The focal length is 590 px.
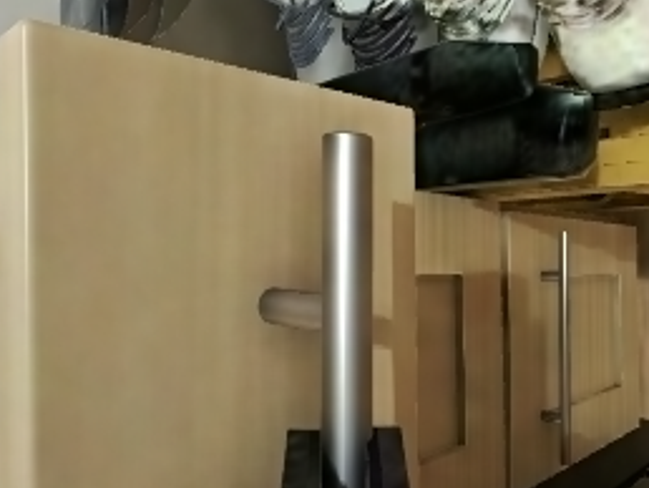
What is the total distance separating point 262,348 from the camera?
0.140m

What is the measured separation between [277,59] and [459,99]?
0.260 m

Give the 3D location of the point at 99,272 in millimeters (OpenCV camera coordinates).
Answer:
(-42, 5, 114)

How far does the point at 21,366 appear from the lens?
0.348ft

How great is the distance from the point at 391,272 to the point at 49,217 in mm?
96

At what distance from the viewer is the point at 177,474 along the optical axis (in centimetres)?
12.5

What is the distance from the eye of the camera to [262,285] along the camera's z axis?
0.461 feet

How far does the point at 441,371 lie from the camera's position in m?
0.437

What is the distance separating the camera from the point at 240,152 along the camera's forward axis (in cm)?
13.6

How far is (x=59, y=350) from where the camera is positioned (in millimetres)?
109

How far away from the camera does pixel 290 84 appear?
5.77 inches

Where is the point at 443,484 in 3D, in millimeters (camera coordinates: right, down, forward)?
(86, 172, 425)
